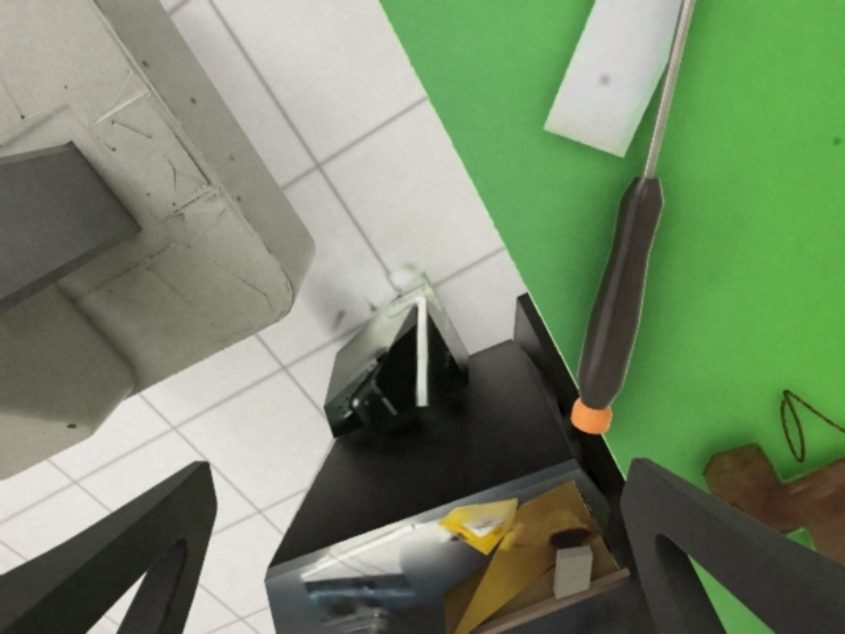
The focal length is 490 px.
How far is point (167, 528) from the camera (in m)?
0.09
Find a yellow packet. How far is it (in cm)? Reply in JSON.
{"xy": [490, 525], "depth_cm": 50.3}
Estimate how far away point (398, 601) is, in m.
0.57
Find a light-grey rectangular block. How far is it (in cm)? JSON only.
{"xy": [565, 579], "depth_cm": 46.8}
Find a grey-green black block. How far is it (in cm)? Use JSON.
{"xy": [431, 354], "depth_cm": 80.0}
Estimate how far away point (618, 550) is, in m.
0.51
